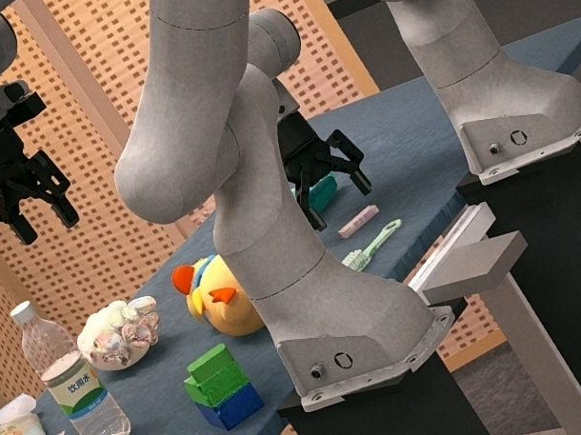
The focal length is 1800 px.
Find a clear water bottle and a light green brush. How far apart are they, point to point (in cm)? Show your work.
Clear water bottle: pixel (51, 348), depth ≈ 234.7 cm
Light green brush: pixel (359, 259), depth ≈ 246.6 cm
Gap in the image plane ≈ 42.1 cm
Depth gap = 246.6 − 234.7 = 11.9 cm
Distance = √(gap in the image plane² + depth gap²) = √(42.1² + 11.9²) = 43.7 cm
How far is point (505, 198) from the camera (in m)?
2.49
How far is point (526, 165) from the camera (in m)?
2.42
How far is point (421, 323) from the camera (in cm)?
209.7
